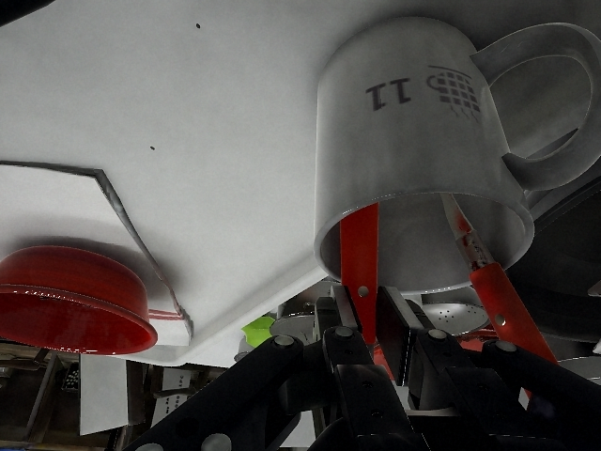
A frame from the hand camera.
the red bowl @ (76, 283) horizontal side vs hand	Left.
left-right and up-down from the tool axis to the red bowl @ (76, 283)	19.3 cm to the left, 4.8 cm down.
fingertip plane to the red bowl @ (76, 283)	15.1 cm.
